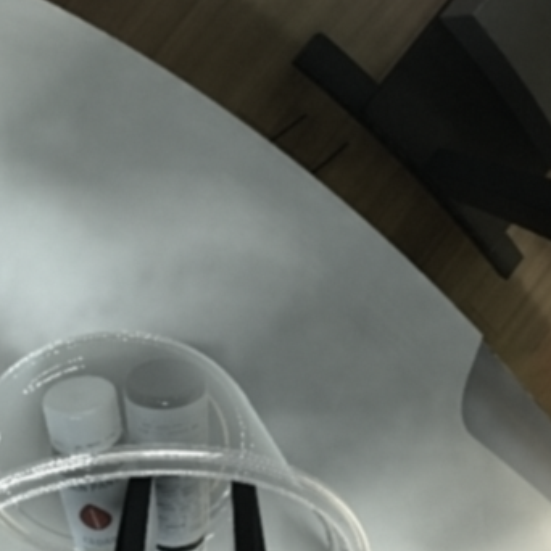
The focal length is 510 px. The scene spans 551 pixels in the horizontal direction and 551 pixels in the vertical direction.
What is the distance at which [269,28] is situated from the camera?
2.669ft

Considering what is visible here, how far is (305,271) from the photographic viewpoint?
15.7cm

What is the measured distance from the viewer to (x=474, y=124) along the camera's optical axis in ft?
2.87

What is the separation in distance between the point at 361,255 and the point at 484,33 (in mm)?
760

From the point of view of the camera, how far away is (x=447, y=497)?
0.22 m

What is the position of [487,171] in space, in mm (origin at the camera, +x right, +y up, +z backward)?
(321, 172, -737)

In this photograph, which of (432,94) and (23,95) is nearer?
(23,95)

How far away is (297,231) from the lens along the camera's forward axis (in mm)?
152

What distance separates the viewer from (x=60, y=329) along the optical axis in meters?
0.14

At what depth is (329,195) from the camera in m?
0.15

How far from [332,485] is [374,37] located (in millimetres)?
879

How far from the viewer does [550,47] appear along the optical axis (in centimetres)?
76.9

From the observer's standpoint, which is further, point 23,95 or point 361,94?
point 361,94

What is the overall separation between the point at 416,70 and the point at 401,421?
2.490 ft

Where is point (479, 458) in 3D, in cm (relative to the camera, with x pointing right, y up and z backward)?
(10.0, -8.1, -22.1)

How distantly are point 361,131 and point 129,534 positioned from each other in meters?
0.91

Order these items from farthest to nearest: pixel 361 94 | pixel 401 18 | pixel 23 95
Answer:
pixel 401 18 > pixel 361 94 > pixel 23 95

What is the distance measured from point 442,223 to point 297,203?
3.196ft

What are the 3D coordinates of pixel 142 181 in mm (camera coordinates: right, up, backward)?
(-34, 26, -132)

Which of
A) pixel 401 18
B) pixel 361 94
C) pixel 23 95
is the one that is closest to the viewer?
pixel 23 95

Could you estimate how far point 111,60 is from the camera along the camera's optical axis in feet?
0.39

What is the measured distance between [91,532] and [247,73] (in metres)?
0.81
